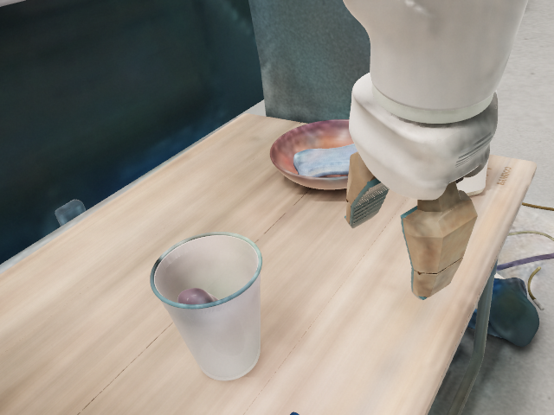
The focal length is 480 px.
- In terms of distance to the camera, which is greater: pixel (396, 394) or pixel (372, 320)? Reply in plain English.
- Pixel (372, 320) is deeper.
- Estimate the real-world distance between the white cup at pixel (222, 275) and pixel (396, 394). Reply in plain English.
- Somewhere around 208 mm.
- Let me know the depth of pixel (402, 320). Reply in plain English.
- I'd estimate 523 mm.
- How far away does the white cup at pixel (222, 275) sit from the point where this was shot? Reply in plain English.
- Roughly 504 mm from the viewpoint.
